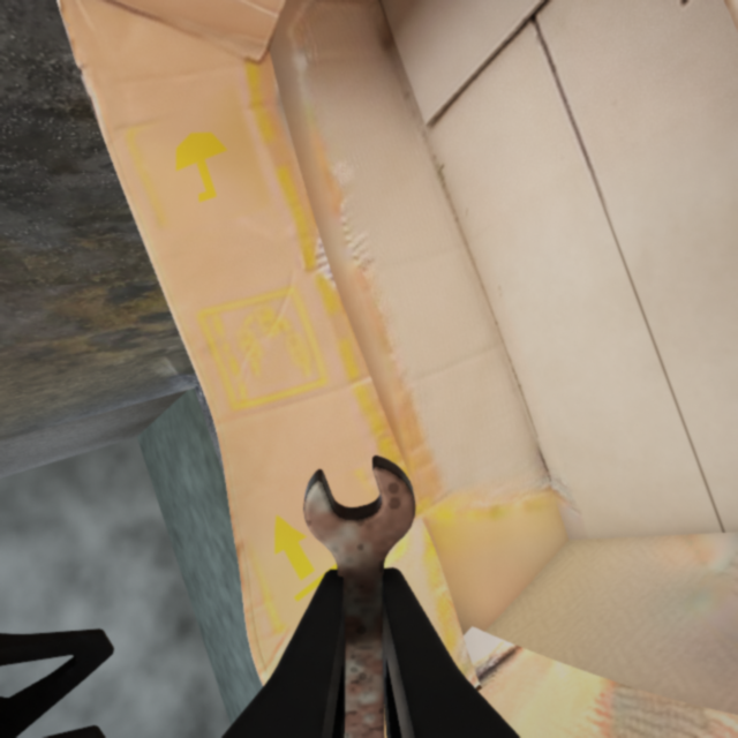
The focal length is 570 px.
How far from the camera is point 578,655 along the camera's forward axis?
354 mm

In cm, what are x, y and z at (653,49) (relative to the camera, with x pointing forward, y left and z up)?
(34.8, -17.4, 19.6)

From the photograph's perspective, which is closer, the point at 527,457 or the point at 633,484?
the point at 633,484

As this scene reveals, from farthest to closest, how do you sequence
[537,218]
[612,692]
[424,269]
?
[424,269] → [537,218] → [612,692]

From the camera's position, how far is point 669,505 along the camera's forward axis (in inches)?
16.37

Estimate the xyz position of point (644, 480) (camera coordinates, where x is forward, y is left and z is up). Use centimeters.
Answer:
(42.7, -20.7, -8.4)

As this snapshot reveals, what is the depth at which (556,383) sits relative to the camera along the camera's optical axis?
0.470m

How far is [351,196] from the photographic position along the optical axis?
0.481 metres

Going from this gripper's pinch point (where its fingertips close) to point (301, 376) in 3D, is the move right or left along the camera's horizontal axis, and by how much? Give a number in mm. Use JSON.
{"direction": "left", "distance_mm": 50}

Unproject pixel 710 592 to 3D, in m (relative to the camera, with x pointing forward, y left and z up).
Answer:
(0.342, -0.206, -0.134)

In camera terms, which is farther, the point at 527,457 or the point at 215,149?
the point at 527,457

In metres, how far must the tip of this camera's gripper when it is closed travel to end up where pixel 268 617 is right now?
0.302

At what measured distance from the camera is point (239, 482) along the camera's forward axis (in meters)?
0.402

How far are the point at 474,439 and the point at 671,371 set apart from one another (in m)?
0.159

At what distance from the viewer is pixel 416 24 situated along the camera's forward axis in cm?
48.6

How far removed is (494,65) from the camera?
0.441 meters

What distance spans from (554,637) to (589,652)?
0.035m

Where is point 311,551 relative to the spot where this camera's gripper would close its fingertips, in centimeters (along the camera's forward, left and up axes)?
(29.1, 3.9, -8.6)

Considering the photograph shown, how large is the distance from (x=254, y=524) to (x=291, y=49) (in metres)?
0.385

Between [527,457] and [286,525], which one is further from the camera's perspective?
[527,457]

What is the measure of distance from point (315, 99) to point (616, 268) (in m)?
0.281

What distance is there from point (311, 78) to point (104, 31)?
160 millimetres

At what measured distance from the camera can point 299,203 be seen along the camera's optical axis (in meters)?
0.443

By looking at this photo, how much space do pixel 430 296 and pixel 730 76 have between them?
0.250 metres

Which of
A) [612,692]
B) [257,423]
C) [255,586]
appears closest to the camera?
[612,692]

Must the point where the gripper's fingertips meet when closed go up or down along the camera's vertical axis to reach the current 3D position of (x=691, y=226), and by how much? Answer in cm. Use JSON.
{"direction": "up", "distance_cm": 13.2}

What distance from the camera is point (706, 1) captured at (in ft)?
1.054
